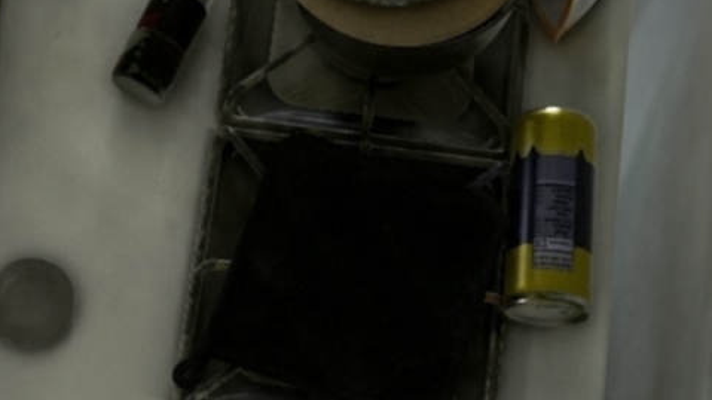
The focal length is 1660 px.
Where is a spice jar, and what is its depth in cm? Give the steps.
Position in the image: (174, 31)
Opposite edges: (145, 6), (197, 32)
Size in the image = √((197 - 145)² + (32 - 6)²) = 58 px
Physical size ≈ 4.1 cm
Distance = focal length × physical size / size in the image = 1660 × 4.1 / 58 = 117.3 cm
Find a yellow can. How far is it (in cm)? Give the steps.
Position in the image: (537, 217)
Opposite edges: (546, 325), (554, 107)
Size in the image = √((554 - 546)² + (325 - 107)²) = 218 px
Physical size ≈ 15.1 cm
Distance = focal length × physical size / size in the image = 1660 × 15.1 / 218 = 115.0 cm
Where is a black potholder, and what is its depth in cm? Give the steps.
Position in the image: (361, 302)
Opposite edges: (233, 256), (470, 337)
Size in the image = √((470 - 233)² + (337 - 256)²) = 250 px
Physical size ≈ 16.9 cm
Distance = focal length × physical size / size in the image = 1660 × 16.9 / 250 = 112.2 cm
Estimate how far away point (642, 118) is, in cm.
143.2
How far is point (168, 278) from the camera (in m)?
1.169
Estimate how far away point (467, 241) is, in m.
1.133
